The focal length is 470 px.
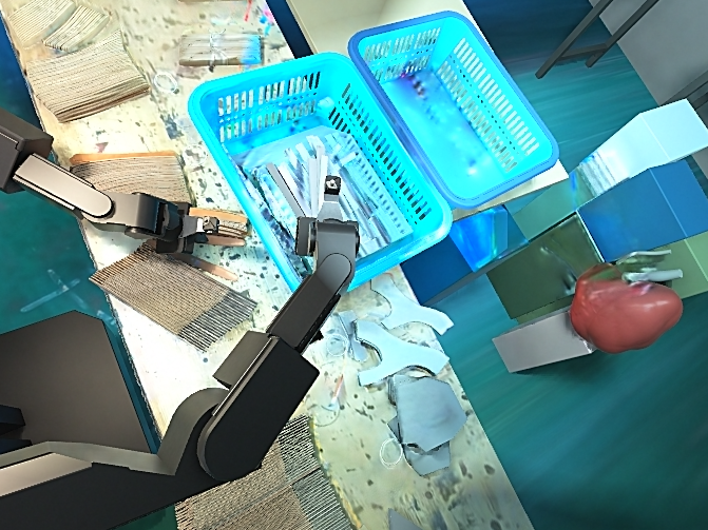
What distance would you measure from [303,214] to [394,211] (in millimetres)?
216

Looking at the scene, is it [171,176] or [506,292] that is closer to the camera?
[171,176]

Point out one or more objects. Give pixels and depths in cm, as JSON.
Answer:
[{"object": "blue plastic basket", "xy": [329, 79], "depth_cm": 113.7}]

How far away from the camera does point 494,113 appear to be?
1.283m

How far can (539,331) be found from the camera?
1.882 m

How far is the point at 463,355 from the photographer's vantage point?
2.132 metres

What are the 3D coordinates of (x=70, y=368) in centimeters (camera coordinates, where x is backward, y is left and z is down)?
(-148.2, 84.5, 31.1)

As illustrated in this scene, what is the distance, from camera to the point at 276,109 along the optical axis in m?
1.126

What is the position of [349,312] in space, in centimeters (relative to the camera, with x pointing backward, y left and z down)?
(-107.3, 0.5, 10.8)

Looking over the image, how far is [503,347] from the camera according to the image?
6.986ft

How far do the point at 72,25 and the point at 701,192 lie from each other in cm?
185.3

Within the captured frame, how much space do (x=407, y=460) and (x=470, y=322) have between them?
1.295 m

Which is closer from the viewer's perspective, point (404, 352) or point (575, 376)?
point (404, 352)

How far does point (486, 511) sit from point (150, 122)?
3.753 ft

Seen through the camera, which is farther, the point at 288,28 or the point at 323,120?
the point at 288,28

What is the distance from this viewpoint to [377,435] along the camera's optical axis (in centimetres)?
99.9

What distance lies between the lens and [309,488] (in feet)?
2.999

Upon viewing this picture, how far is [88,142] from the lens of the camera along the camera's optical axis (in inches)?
41.24
